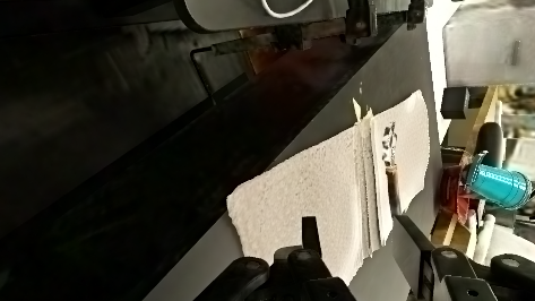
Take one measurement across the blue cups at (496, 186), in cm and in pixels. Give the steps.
Physical size ≈ 8.3 cm
Opposite edges: (493, 202), (500, 168)
Apparent size = √((500 − 493)² + (202 − 168)²) = 35 px
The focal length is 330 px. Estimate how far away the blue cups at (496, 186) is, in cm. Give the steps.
Distance = focal length × physical size / apparent size = 330 × 8.3 / 35 = 78.3 cm
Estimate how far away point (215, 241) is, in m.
0.274
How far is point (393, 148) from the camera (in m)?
0.529
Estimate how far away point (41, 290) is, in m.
0.285
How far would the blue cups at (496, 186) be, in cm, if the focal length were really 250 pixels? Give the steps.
Distance = focal length × physical size / apparent size = 250 × 8.3 / 35 = 59.3 cm
